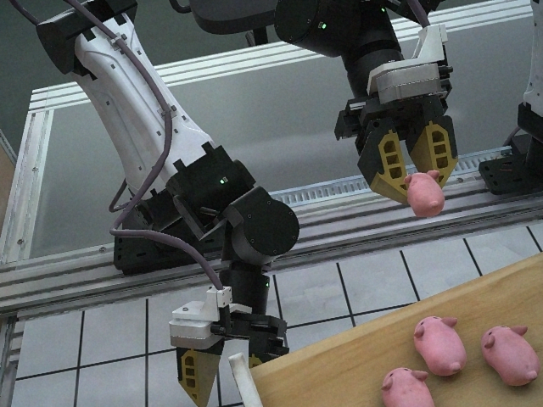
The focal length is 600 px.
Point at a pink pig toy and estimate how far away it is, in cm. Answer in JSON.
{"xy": [424, 186], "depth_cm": 52.0}
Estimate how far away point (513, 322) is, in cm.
46.0
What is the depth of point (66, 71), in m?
0.71
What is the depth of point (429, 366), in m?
0.43
